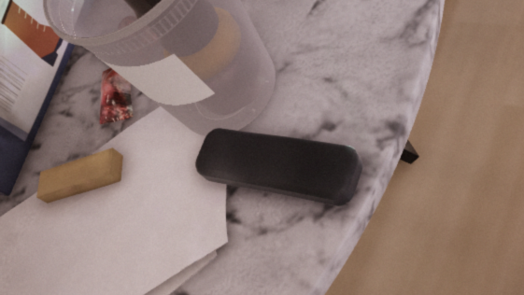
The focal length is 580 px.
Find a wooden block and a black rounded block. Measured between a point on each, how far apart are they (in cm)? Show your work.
Wooden block: pixel (105, 164), depth ≈ 46.0 cm
Black rounded block: pixel (321, 178), depth ≈ 37.6 cm
Difference across the image ≈ 17.1 cm
Depth difference = 46.0 - 37.6 = 8.4 cm
Total distance = √(difference across the image² + depth difference²) = √(17.1² + 8.4²) = 19.1 cm
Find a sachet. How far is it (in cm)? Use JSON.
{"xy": [116, 105], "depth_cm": 50.1}
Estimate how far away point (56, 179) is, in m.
0.476
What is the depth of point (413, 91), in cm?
39.7
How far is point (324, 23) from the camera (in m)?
0.451
